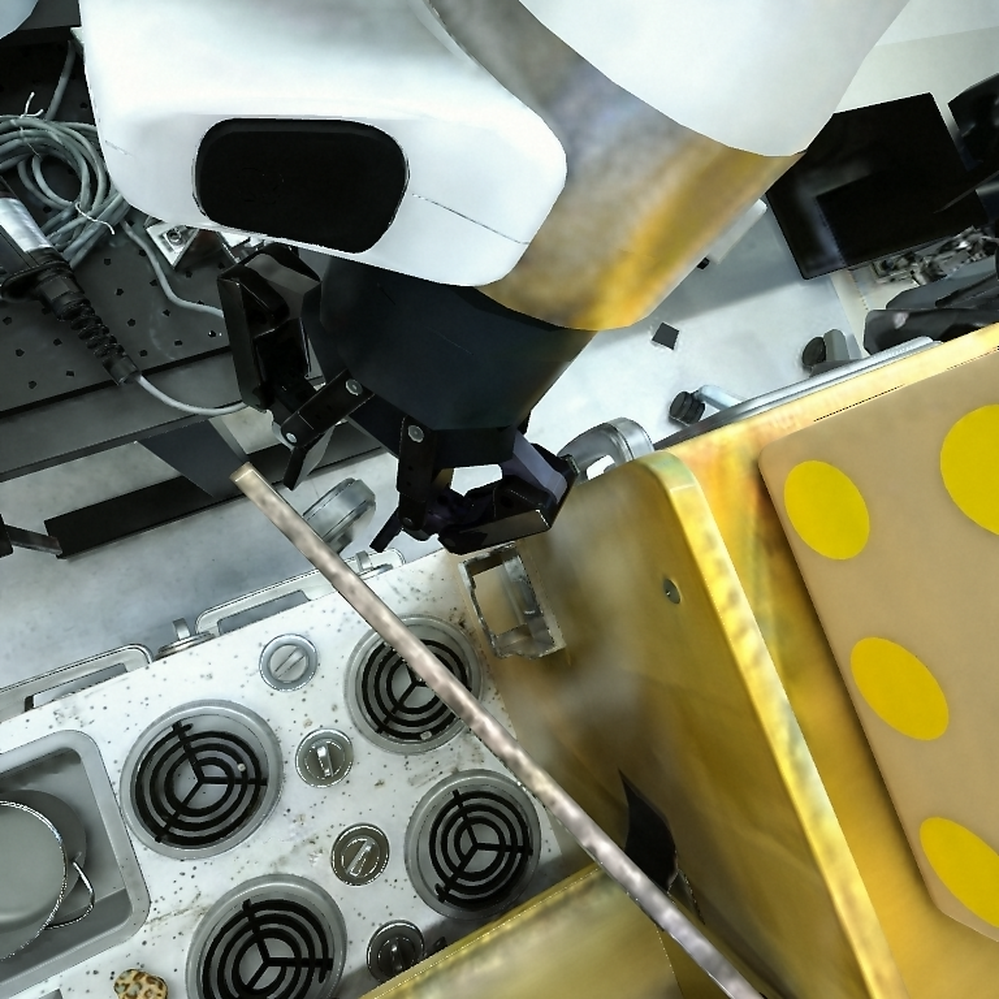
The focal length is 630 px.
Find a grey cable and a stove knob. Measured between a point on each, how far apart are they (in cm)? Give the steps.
Grey cable: pixel (52, 141), depth ~ 44.8 cm
Stove knob: pixel (389, 954), depth ~ 57.1 cm
Difference across the image ~ 70.5 cm
Depth difference = 57.1 - 44.8 = 12.3 cm
Straight-line distance = sqrt(difference across the image**2 + depth difference**2) = sqrt(70.5**2 + 12.3**2) = 71.6 cm
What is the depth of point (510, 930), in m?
0.379
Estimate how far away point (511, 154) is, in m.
0.097
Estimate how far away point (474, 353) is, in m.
0.149
